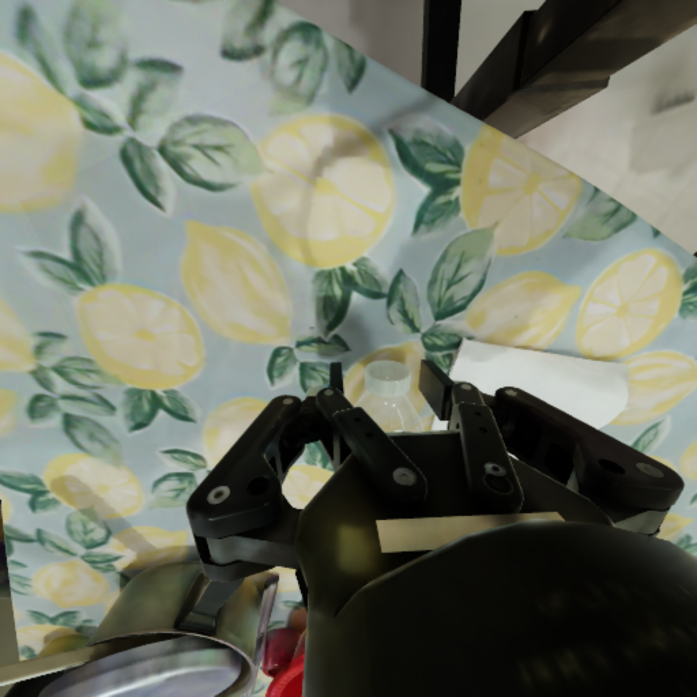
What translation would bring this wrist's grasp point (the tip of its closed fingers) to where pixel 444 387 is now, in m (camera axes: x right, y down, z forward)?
(0.029, 0.004, -0.039)

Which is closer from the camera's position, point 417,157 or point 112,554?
point 417,157

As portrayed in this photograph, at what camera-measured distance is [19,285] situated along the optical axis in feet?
0.50

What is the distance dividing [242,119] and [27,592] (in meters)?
0.49

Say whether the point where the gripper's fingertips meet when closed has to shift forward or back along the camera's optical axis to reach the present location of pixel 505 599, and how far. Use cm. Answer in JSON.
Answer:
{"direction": "back", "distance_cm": 14.2}

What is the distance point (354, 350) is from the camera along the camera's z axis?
0.594 feet

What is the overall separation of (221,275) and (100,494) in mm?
230

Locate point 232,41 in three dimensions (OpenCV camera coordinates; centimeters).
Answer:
(-5.4, -14.3, 11.7)

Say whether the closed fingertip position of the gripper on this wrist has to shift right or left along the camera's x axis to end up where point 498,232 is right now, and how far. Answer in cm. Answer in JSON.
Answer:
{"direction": "right", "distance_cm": 7.2}

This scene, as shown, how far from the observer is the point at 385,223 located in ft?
0.49

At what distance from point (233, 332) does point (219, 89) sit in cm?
12.7

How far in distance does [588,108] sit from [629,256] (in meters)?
1.01

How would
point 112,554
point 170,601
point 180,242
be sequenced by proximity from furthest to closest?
point 112,554
point 170,601
point 180,242

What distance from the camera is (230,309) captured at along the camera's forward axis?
165 mm

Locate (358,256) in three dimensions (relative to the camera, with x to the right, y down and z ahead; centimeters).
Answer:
(0.6, -5.7, 15.7)

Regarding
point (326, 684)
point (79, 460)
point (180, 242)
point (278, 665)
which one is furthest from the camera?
point (278, 665)

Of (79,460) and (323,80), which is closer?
(323,80)

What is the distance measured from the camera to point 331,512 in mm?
65

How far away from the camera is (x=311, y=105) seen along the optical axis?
0.419ft

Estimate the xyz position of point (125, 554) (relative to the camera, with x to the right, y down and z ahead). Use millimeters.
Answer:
(-223, 207, 253)

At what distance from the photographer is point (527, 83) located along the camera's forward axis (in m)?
0.24

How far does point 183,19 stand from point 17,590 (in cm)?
50.9

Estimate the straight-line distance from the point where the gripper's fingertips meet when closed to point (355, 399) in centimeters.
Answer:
3.9

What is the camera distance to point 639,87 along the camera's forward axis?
72.9cm

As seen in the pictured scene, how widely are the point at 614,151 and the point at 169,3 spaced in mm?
1220

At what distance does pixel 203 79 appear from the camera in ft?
0.40

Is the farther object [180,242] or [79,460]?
[79,460]
